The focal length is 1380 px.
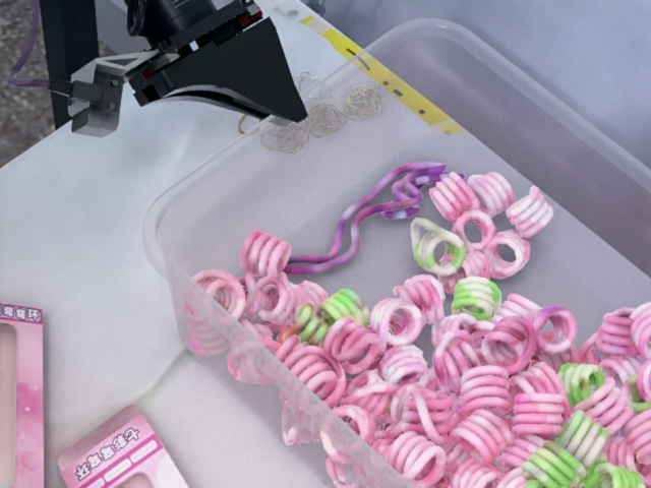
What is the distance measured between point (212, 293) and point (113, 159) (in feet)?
0.804

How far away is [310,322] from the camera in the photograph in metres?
1.015

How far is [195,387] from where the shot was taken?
1.077 meters

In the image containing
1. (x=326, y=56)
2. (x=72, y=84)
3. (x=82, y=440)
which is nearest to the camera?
(x=72, y=84)

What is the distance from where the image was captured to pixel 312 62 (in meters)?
1.274

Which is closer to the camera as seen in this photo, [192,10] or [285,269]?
[192,10]

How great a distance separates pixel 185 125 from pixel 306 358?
0.334 metres

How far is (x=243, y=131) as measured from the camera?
1223 mm

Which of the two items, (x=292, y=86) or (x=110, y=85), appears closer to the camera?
(x=110, y=85)

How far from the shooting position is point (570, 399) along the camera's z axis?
3.284 ft

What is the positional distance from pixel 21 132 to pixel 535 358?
3.799ft

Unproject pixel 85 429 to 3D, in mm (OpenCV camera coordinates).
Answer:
(-183, 142, 1050)

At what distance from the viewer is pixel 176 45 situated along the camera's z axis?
0.982 m

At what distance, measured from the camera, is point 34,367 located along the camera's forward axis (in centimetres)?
105.4

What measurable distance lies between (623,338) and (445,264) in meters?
0.170

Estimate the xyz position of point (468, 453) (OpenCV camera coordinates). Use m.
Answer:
(0.100, 0.147, 0.961)

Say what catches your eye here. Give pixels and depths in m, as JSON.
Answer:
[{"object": "pink coiled toy", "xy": [437, 411], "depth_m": 0.971}, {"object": "wavy purple toy", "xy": [420, 180], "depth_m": 1.184}]

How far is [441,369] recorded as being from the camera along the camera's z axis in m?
0.988
